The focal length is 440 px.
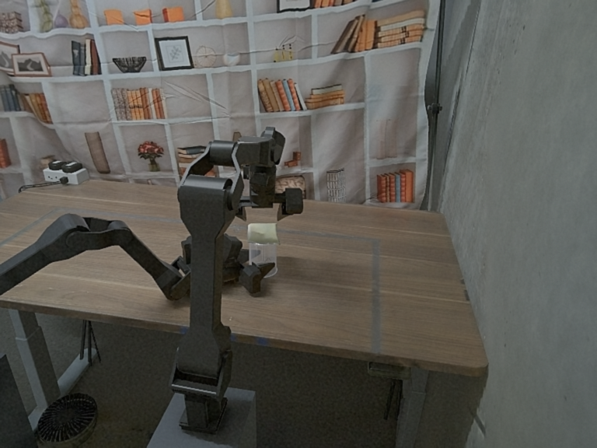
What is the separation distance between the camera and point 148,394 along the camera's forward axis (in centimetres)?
185.6

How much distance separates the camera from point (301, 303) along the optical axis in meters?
1.02

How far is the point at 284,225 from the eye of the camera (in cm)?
138.0

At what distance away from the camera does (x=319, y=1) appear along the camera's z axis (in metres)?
1.32

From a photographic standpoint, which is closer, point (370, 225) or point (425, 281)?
point (425, 281)

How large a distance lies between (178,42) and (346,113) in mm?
591

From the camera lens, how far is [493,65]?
3.620 feet

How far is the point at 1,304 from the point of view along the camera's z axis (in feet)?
3.31

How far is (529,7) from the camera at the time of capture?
88.5 cm

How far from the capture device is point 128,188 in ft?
5.29

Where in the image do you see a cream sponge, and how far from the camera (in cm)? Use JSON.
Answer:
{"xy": [264, 232], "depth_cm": 110.1}

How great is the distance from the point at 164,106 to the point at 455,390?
125.2 cm

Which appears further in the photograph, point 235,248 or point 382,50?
point 382,50

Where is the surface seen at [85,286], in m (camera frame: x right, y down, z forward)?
(-0.513, 0.151, 1.058)

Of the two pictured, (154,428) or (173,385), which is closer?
(173,385)

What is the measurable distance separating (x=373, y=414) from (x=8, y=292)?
1.40 m

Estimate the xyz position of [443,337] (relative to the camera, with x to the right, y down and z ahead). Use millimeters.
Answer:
(308, 242, 932)

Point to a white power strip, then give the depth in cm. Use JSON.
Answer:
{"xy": [75, 169], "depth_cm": 161.7}

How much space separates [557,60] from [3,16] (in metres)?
1.60
